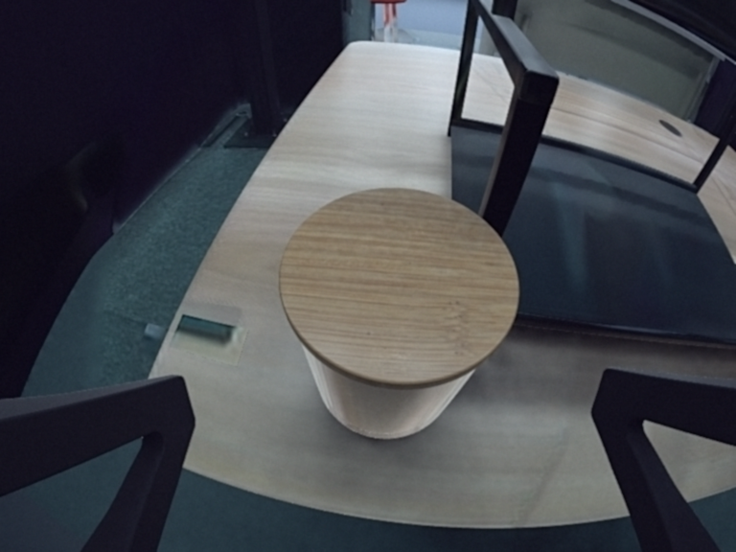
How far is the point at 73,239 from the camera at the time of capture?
84.3cm

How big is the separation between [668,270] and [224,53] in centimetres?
150.2

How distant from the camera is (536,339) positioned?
17.4 centimetres

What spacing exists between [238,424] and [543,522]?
0.496ft

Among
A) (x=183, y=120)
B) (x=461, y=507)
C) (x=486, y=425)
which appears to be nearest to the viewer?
(x=461, y=507)

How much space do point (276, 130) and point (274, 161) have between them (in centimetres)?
122.2

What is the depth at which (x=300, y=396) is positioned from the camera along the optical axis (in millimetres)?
157

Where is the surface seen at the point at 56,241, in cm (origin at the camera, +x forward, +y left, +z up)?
(76.8, 96.3, 10.8)

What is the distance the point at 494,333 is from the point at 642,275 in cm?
18.7

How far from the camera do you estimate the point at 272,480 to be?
13.2 cm

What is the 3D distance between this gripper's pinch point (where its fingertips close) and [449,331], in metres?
0.02

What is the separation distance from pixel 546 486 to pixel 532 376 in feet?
0.19

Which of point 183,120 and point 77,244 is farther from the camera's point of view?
point 183,120

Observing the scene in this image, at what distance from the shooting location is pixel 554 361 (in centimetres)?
16.6

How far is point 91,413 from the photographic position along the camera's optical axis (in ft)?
0.13

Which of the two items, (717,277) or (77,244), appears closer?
(717,277)

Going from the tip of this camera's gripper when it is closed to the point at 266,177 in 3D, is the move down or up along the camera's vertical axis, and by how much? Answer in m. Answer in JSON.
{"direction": "up", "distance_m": 0.105}

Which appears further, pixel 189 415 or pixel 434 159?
pixel 434 159

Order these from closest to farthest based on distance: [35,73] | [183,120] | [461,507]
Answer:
[461,507], [35,73], [183,120]

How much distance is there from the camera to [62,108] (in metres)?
0.65

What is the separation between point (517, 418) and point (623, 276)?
123 millimetres

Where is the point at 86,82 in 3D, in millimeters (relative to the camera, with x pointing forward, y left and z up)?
(679, 832, 571)

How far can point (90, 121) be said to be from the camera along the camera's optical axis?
0.76m

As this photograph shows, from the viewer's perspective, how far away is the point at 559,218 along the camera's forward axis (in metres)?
0.21

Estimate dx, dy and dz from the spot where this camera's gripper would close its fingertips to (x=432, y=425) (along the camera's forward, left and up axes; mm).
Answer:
(78, -22, -40)

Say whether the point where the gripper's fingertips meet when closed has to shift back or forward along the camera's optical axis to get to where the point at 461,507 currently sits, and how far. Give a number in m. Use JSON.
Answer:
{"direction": "forward", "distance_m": 0.054}

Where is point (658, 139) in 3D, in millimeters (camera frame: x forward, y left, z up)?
(347, -414, 195)
